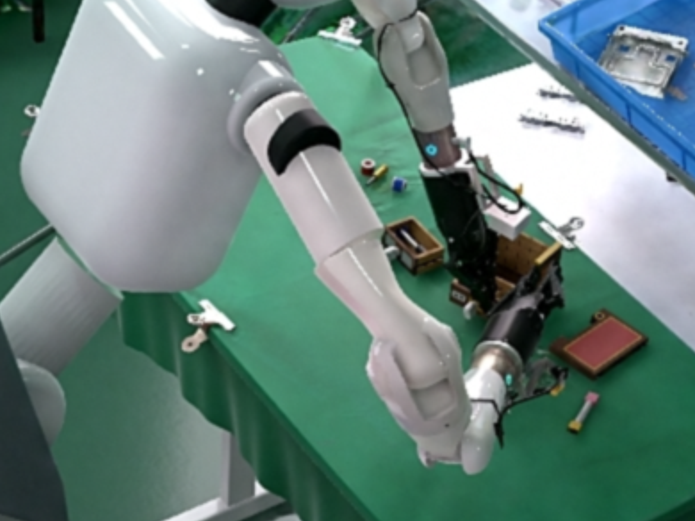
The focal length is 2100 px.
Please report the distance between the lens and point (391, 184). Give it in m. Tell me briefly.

Around 3.37 m.

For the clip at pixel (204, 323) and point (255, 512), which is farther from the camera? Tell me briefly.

Point (255, 512) is deeper.

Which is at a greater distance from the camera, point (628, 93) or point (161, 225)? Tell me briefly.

That would be point (628, 93).

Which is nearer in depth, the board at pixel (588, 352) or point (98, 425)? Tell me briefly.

It looks like the board at pixel (588, 352) is nearer.

